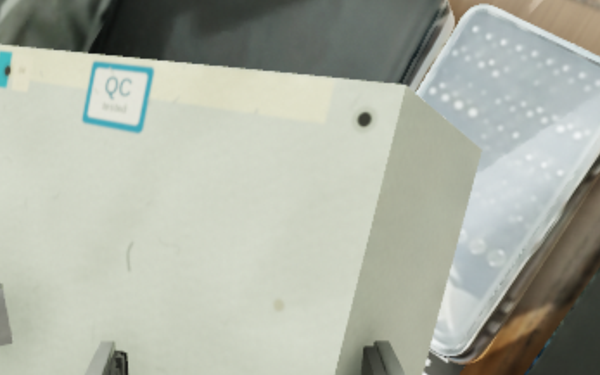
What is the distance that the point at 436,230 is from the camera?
0.627ft

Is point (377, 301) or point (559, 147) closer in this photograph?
point (377, 301)

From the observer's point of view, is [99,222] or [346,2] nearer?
[99,222]

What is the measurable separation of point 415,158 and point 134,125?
8.3 centimetres

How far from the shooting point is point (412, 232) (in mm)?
170

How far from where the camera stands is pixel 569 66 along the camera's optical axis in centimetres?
32.1

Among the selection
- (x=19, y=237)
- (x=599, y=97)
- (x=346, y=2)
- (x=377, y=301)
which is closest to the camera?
(x=377, y=301)

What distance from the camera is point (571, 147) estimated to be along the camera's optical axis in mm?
311

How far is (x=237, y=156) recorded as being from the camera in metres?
0.16

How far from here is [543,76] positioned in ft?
1.06

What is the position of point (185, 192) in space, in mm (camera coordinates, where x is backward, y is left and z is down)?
(-167, 33, 2)

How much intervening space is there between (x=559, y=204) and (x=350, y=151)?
197 millimetres

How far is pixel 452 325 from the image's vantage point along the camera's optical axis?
0.31 metres

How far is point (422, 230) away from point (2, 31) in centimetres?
38.1

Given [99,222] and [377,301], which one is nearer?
[377,301]

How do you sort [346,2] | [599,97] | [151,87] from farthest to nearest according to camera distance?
[346,2], [599,97], [151,87]

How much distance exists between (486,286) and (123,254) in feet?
0.67

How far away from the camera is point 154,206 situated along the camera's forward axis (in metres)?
0.17

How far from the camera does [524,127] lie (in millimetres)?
322

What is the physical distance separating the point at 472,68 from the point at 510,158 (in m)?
0.06

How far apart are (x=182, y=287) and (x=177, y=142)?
0.04 metres

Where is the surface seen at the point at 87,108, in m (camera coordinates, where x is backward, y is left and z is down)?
(-0.189, 0.069, -0.025)

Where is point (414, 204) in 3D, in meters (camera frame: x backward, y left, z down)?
(-0.166, -0.030, 0.005)
